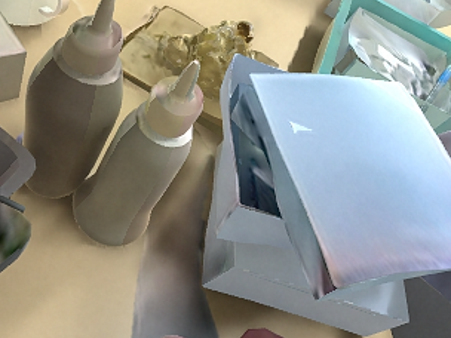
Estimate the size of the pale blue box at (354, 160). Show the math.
Physical size ≈ 13.1 cm
Opposite edges: (315, 74), (409, 278)
Apparent size = √((409 − 315)² + (278 − 74)²) = 225 px
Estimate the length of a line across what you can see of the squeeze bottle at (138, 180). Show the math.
Physical size ≈ 4.1 cm
Opposite edges: (102, 159), (162, 194)
Apparent size = √((162 − 102)² + (194 − 159)²) = 69 px
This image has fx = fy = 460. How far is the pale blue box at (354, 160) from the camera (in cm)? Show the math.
Depth = focal length × physical size / apparent size = 460 × 13.1 / 225 = 26.8 cm
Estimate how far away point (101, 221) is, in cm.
28.8
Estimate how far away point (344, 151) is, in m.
0.266
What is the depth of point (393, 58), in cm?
51.4
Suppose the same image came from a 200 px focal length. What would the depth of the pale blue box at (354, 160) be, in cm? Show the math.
Depth = focal length × physical size / apparent size = 200 × 13.1 / 225 = 11.6 cm
